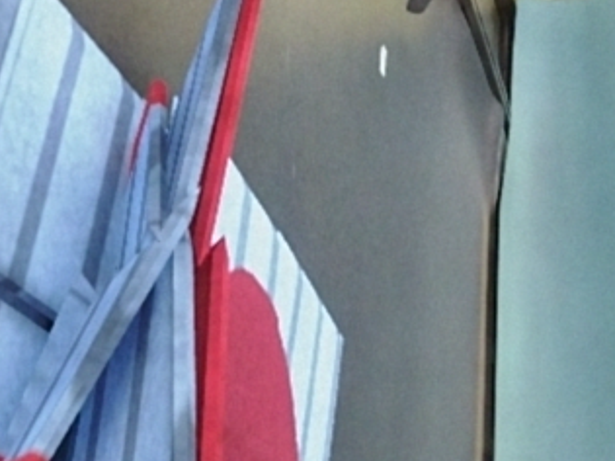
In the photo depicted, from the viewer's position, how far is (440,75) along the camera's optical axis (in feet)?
2.244

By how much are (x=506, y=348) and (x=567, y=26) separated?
34.4cm

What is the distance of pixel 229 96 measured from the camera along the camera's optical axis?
0.213m

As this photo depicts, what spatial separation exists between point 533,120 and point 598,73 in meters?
0.081

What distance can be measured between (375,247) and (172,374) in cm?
33.5

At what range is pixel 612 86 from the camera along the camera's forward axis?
0.857 meters

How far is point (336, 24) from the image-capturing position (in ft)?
1.561

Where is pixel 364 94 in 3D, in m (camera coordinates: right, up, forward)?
(0.030, 0.072, 0.508)

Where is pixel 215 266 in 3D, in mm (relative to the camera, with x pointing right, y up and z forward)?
(-19, -8, 200)

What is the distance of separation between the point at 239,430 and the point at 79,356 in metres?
0.098

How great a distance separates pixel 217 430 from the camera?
0.564 ft

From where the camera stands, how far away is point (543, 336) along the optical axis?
2.462 ft

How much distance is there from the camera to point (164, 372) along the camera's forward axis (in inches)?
7.06

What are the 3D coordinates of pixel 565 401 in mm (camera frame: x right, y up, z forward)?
(198, -131, 725)

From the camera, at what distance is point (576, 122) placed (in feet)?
2.785

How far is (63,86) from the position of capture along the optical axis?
0.790 feet
